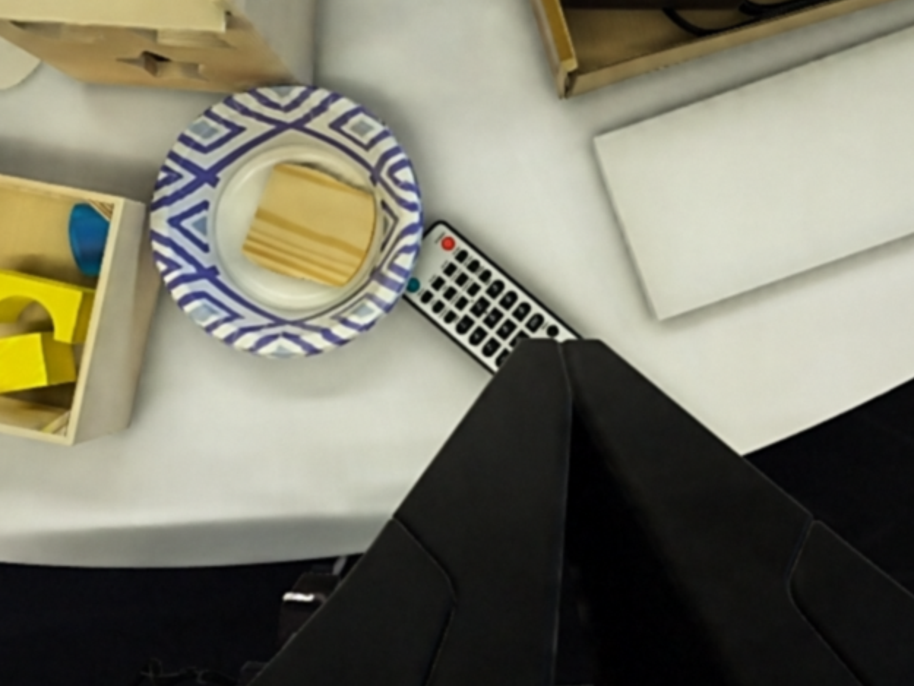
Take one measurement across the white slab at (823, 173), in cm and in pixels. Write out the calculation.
True size ≈ 11.4 cm
Opposite edges: (787, 70), (851, 254)
Apparent size = √((851 - 787)² + (254 - 70)²) = 195 px
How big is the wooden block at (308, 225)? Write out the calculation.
True size ≈ 7.1 cm
Opposite edges: (257, 206), (369, 249)
Apparent size = √((369 - 257)² + (249 - 206)²) = 120 px
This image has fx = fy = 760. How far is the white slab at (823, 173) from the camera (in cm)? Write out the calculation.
Depth = focal length · true size / apparent size = 760 · 11.4 / 195 = 44.4 cm
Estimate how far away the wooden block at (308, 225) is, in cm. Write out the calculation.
Depth = focal length · true size / apparent size = 760 · 7.1 / 120 = 45.0 cm
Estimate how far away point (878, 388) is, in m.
0.454
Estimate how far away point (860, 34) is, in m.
0.458
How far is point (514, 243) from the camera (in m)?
0.457
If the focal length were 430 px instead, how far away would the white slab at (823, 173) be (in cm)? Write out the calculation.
Depth = focal length · true size / apparent size = 430 · 11.4 / 195 = 25.1 cm
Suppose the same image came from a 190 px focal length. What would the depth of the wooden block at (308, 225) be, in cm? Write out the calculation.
Depth = focal length · true size / apparent size = 190 · 7.1 / 120 = 11.2 cm
